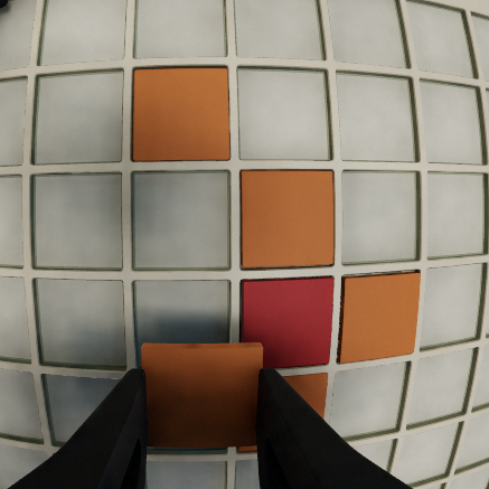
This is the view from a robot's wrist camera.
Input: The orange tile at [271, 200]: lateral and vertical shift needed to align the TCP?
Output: right: 19 mm, up: 30 mm
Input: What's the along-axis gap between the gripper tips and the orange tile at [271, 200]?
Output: 37 mm
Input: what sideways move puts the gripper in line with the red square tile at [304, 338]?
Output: right: 29 mm
